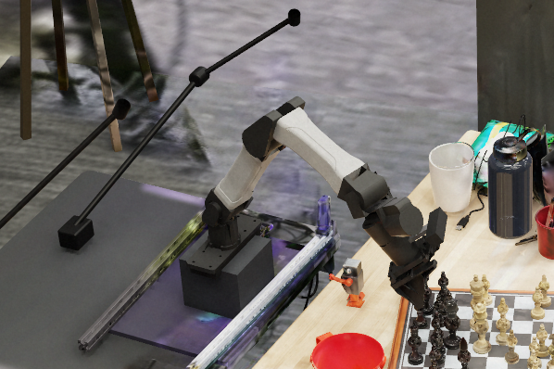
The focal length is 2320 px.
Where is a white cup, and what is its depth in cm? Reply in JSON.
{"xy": [444, 169], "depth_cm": 478.0}
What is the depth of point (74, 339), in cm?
480.0
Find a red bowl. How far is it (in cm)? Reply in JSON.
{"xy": [348, 362], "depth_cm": 444.4}
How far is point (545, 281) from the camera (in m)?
4.527
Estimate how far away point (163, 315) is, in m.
4.833
